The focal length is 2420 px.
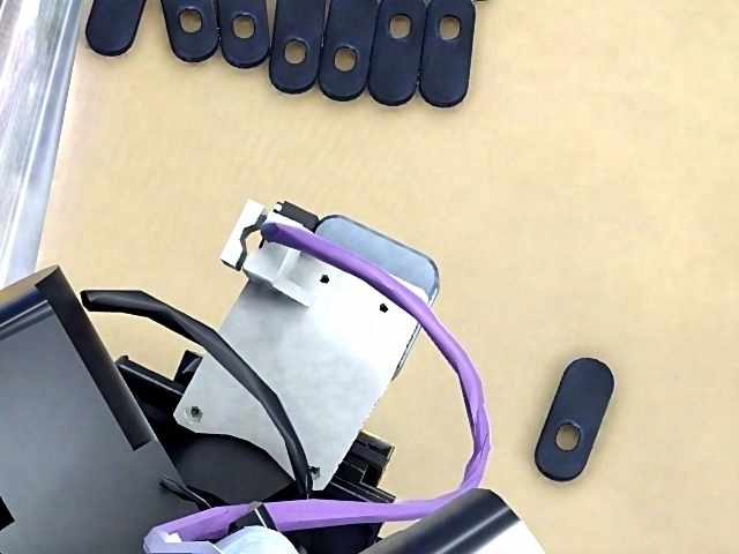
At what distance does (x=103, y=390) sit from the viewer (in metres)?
0.654

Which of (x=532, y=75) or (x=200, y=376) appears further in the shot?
(x=532, y=75)

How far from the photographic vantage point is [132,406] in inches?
26.12

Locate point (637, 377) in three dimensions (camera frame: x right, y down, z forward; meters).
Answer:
(0.102, 0.038, 0.920)

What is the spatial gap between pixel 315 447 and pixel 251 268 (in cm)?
6.2

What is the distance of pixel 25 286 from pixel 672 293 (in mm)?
348

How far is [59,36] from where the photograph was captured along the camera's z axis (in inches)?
38.68

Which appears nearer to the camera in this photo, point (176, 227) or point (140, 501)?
point (140, 501)

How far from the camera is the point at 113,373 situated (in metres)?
0.662

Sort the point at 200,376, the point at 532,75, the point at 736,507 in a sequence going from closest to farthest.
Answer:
the point at 200,376, the point at 736,507, the point at 532,75

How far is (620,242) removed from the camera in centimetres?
93.9

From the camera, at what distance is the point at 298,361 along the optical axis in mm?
729

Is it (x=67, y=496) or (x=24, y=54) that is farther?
(x=24, y=54)

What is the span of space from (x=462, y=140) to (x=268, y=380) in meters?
0.246

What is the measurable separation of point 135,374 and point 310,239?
9.2 centimetres

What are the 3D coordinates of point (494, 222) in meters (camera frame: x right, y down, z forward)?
(0.049, -0.021, 0.941)

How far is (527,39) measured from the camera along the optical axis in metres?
0.967

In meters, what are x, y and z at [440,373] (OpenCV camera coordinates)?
(0.027, 0.037, 0.919)

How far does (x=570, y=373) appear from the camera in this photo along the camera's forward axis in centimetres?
91.5

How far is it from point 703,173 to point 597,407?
10.8cm

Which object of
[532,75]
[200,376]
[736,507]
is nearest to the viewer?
[200,376]

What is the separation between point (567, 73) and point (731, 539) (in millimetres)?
197

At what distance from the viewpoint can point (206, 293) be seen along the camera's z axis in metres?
0.929
